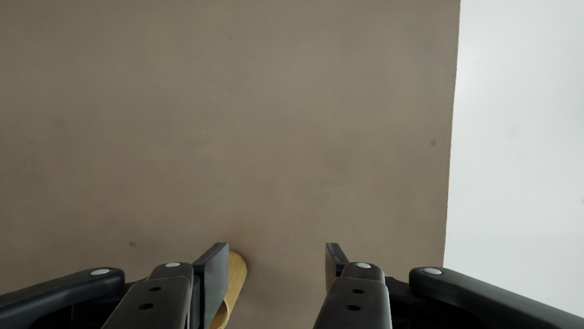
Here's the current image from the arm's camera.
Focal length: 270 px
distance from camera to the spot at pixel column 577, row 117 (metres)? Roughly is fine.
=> 0.49 m.
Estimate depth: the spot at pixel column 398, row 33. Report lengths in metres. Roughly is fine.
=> 0.48 m.
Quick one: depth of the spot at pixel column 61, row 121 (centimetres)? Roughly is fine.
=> 52 cm.
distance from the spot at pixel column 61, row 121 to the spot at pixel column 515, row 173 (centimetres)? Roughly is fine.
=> 85 cm.
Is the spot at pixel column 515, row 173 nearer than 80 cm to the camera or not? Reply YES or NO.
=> YES.
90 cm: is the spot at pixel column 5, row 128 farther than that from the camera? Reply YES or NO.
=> NO.
